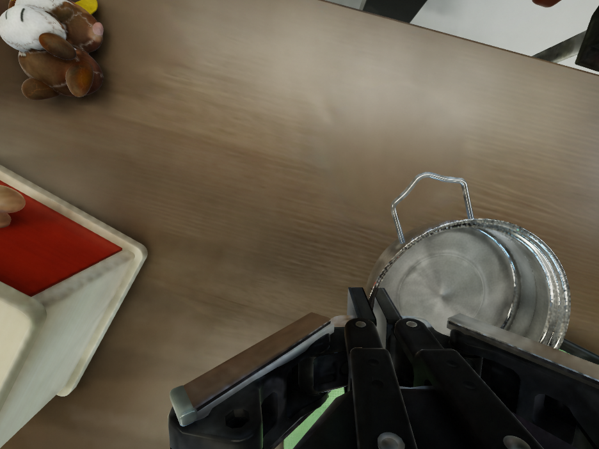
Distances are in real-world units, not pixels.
The direct distance between point (519,333) and point (80,58) works out to 31 cm.
Point (80,58) and point (519,333) differ in depth, and the closer of them is point (519,333).
Seen from the camera, point (338,426) lies at a depth of 8 cm.
From the lens, point (592,162) is about 23 cm away.
